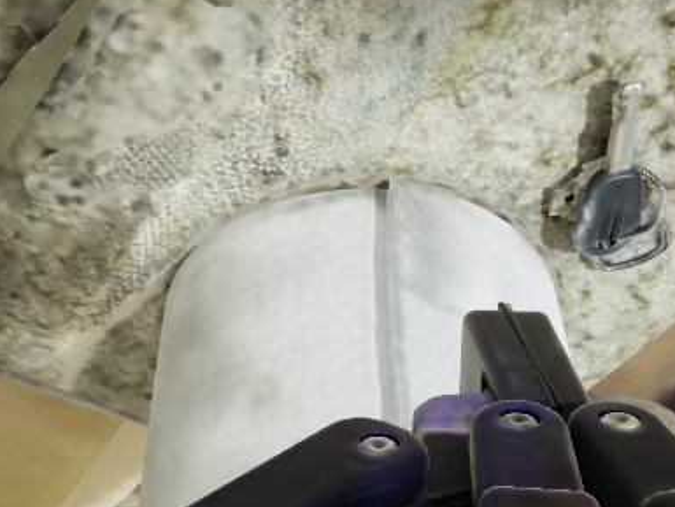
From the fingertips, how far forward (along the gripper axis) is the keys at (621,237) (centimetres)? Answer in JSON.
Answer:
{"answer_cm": 13.6}
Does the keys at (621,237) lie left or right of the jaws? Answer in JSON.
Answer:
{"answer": "right"}
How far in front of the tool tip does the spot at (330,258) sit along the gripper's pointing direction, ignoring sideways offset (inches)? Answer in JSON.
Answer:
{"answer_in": 4.5}
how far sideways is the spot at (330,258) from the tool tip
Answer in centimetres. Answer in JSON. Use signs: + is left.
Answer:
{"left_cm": 2.6}
